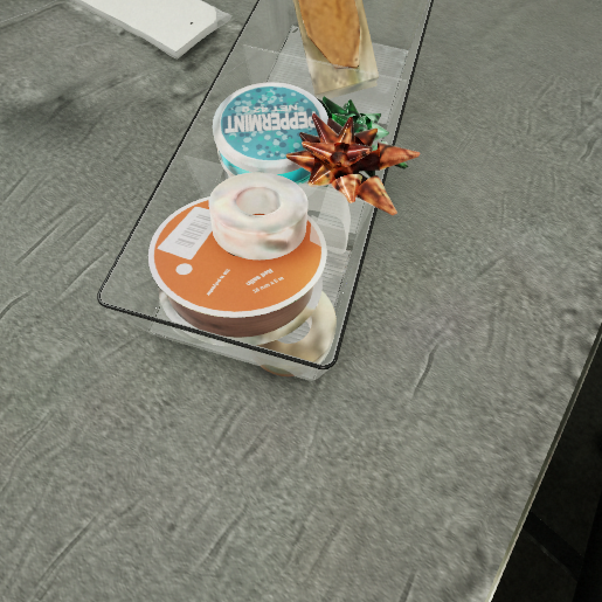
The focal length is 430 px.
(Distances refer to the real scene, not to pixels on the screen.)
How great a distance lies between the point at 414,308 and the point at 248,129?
162mm

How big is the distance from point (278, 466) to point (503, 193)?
260 mm

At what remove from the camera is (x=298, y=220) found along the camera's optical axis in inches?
9.13

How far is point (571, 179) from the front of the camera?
0.335m

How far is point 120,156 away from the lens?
337mm

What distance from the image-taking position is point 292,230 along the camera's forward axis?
0.761 feet

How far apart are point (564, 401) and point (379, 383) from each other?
114mm

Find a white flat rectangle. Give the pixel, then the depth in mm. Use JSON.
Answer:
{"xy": [150, 9], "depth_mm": 394}

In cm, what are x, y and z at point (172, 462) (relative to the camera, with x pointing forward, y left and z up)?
(24.6, 7.4, -9.3)

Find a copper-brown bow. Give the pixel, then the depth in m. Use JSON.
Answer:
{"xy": [329, 154], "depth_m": 0.252}

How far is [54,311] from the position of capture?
28.2 centimetres

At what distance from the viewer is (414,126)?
351mm

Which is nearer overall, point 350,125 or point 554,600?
point 350,125

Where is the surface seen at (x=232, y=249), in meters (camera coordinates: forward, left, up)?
(0.237, 0.038, 0.028)

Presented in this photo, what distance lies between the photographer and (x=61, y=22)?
1.321ft

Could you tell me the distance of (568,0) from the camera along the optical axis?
1.412 feet

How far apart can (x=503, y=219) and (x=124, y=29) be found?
14.86 inches

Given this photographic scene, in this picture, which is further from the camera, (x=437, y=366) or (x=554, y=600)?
(x=554, y=600)

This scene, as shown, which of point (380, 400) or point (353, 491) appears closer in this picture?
point (353, 491)
